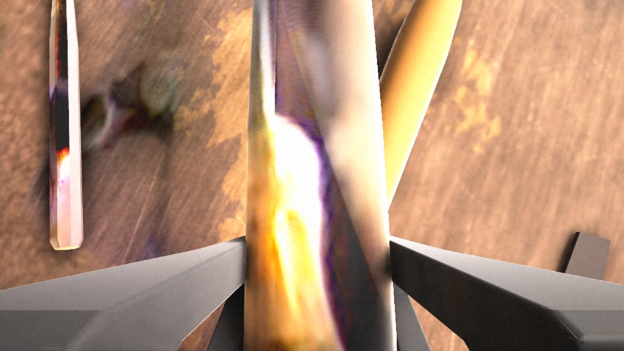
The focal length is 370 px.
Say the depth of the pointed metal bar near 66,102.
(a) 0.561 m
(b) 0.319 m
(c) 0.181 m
(c)
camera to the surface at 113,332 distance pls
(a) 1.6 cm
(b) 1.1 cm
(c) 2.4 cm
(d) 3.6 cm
(d)
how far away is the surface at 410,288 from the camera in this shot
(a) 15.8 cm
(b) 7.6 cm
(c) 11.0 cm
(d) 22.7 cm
(b)
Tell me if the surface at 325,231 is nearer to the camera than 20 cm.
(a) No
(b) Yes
(b)
